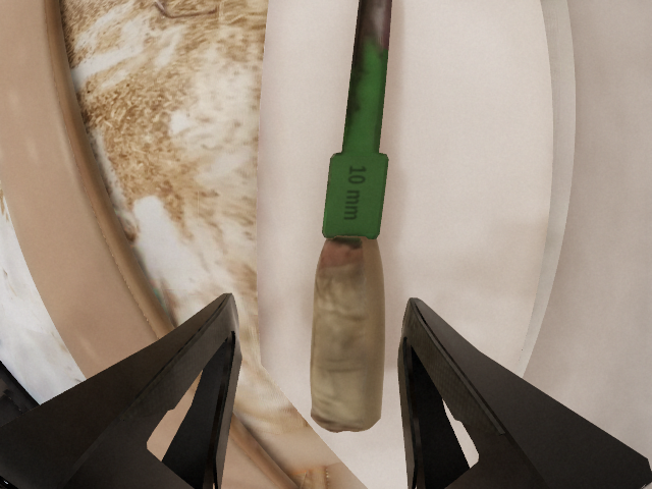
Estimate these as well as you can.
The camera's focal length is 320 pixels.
**Question:** Could you figure out which of the chisel at column 344, row 389 and the point at column 395, row 366 is farther away?
**Answer:** The point at column 395, row 366.

**Question:** How far from the camera would you say the point at column 70, row 230 is?
**Answer:** 16.2 cm.

**Question:** Estimate how far the point at column 444, row 221 lies from the point at column 491, row 59 in the physical scene.
**Answer:** 7.5 cm.

**Question:** Between the point at column 442, row 358 and the point at column 491, row 59, which is further from where the shot was taken?
**Answer:** The point at column 491, row 59.

**Question:** Check the photo: how much farther is the point at column 93, row 214 than the point at column 337, row 42?
**Answer:** 4.5 cm.

**Question:** At what distance from the camera does the point at column 444, row 221 appear?
**Answer:** 12.6 cm.

